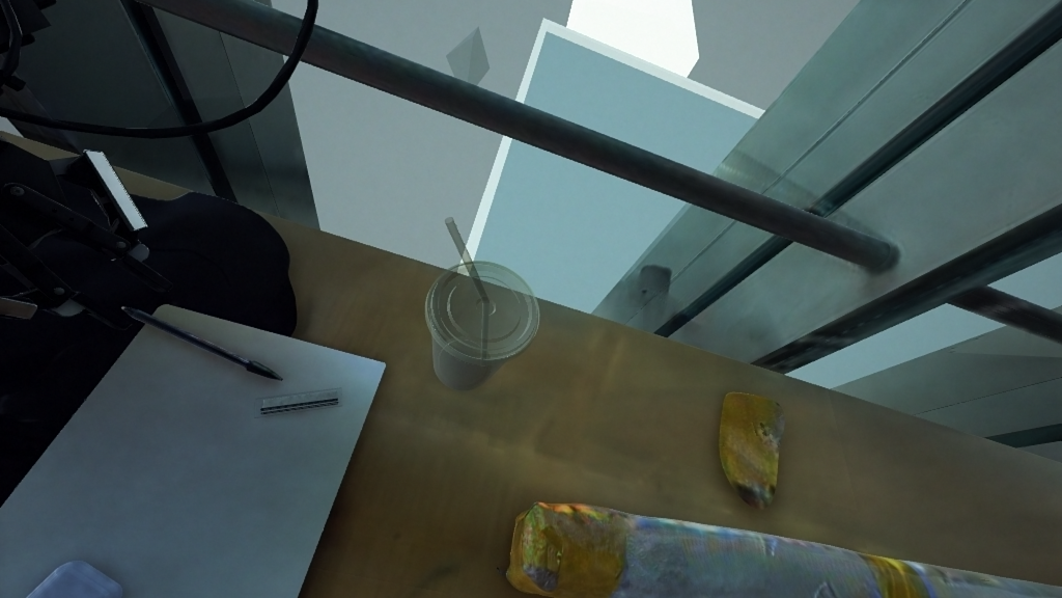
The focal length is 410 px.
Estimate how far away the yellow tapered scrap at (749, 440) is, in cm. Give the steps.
Actual span ≈ 11.9 cm
Edge pixels: (741, 499), (756, 395)
Apparent span = √((756 − 741)² + (499 − 395)²) = 105 px
Distance = focal length × actual span ÷ apparent span = 410 × 11.9 ÷ 105 = 46.5 cm
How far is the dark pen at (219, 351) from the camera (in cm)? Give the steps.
Actual span ≈ 14.6 cm
Edge pixels: (121, 308), (283, 379)
Apparent span = √((283 − 121)² + (379 − 308)²) = 177 px
Distance = focal length × actual span ÷ apparent span = 410 × 14.6 ÷ 177 = 33.8 cm
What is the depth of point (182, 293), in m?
0.375
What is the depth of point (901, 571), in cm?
40.1
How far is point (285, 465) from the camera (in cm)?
33.5
